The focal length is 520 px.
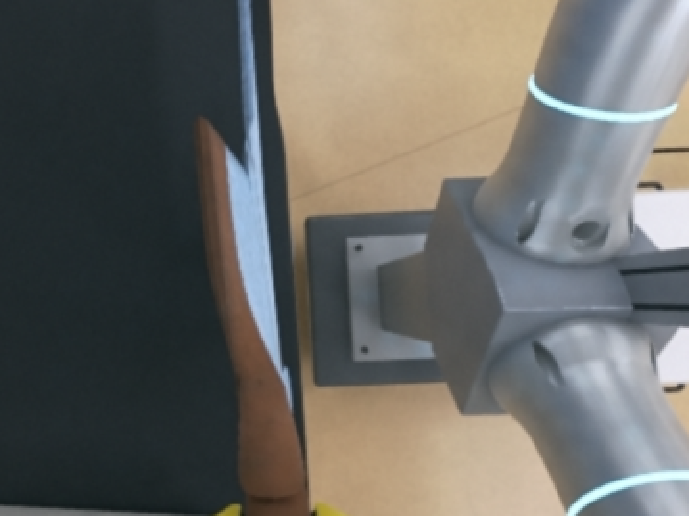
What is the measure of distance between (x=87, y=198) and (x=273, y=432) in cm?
56.3

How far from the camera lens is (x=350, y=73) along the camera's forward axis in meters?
1.42

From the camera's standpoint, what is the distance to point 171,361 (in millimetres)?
567

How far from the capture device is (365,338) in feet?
3.89

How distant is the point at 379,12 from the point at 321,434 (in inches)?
44.87

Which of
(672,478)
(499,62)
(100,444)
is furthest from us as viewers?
(499,62)

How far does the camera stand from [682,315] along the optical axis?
0.51 meters

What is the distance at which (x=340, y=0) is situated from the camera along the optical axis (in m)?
1.43

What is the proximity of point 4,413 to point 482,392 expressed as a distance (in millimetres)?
554

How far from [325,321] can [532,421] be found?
0.68 metres

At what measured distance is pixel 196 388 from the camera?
569 mm

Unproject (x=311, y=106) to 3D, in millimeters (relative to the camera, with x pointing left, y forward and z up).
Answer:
(99, 1398, 408)

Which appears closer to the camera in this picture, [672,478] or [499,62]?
[672,478]

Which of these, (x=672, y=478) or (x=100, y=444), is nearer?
(x=672, y=478)

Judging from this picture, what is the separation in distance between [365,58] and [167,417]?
1.16 metres

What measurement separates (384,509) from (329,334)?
19.69 inches

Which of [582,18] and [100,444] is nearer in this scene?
[582,18]

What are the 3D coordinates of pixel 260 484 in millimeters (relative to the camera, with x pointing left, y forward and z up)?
(16, 91, -41)

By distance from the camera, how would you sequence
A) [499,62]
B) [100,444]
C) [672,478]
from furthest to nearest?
[499,62]
[100,444]
[672,478]

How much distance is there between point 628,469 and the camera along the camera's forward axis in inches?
18.68

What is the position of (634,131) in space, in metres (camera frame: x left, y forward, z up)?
(-0.250, 0.512, 0.112)

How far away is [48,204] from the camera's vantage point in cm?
55.9

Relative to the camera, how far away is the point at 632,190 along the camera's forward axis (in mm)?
571
